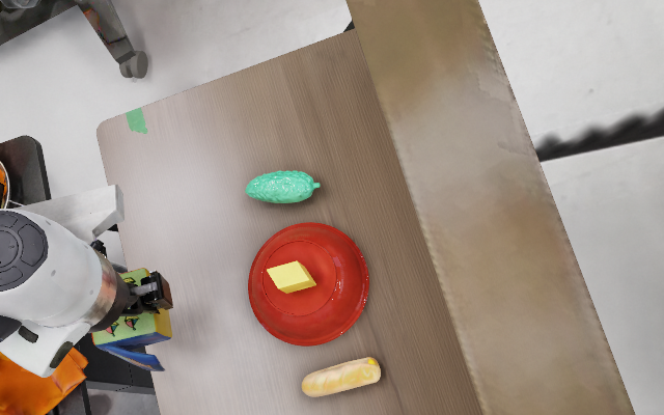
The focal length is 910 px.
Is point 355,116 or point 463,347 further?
point 355,116

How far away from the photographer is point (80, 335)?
0.883 m

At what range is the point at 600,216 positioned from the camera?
176.9 centimetres

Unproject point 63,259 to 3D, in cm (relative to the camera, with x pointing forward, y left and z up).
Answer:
(77.0, 22.7, -4.4)

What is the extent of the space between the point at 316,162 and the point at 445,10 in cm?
26.4

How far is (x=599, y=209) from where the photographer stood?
1.773m

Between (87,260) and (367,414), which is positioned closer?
(87,260)

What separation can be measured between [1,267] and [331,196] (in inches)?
20.88

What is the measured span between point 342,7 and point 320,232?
3.158 ft

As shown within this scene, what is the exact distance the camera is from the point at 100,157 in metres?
2.027

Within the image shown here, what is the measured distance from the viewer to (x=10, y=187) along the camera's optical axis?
124.7 centimetres

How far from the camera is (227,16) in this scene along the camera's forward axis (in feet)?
6.700

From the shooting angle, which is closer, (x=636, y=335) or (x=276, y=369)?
(x=276, y=369)

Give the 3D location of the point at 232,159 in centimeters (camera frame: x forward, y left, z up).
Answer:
(123.0, 13.4, 6.5)

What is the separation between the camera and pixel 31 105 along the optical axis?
6.872 feet

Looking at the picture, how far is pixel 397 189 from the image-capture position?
1.173 m

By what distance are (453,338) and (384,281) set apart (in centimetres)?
11.2
